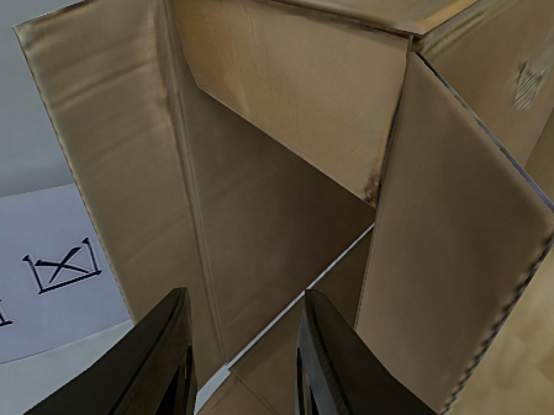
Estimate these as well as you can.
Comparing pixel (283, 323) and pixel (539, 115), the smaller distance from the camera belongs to pixel (539, 115).
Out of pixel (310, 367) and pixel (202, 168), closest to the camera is pixel (310, 367).
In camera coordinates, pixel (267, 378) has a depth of 413 mm.
